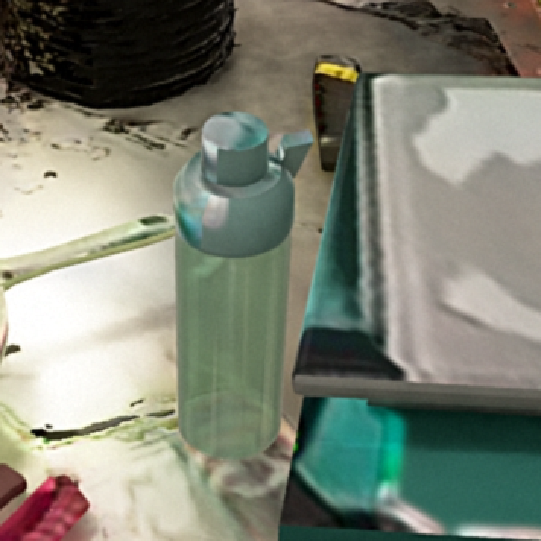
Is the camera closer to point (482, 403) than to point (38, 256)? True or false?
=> true
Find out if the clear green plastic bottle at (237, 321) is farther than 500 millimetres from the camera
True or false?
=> true
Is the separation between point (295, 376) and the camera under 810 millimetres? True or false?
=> true
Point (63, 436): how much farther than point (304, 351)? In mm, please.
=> 251 millimetres
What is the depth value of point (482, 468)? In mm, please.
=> 634 millimetres
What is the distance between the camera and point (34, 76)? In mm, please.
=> 1157 millimetres
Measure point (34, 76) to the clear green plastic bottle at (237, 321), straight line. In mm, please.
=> 464 millimetres
